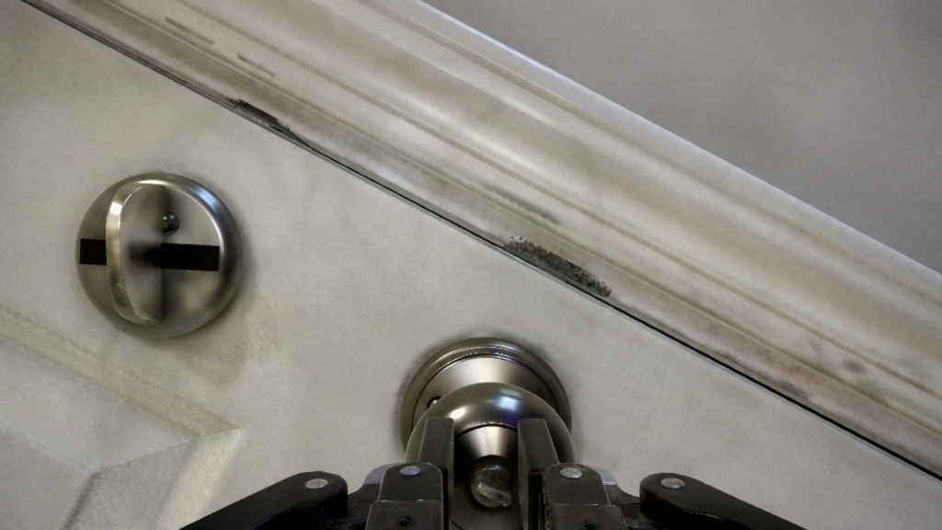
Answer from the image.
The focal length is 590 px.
The approach depth from the fingertips to the spot at pixel (212,360) is about 6.3 cm.
The approach depth from the fingertips to the spot at pixel (654,240) is about 6.9 cm.
The approach depth from the fingertips to the spot at pixel (236,61) is about 7.1 cm.
To face the spot at pixel (654,240) head-on, the arm should shift in its camera frame up.
The gripper is lined up with the spot at pixel (236,61) once it moves 9.7 cm left and 13.2 cm up.
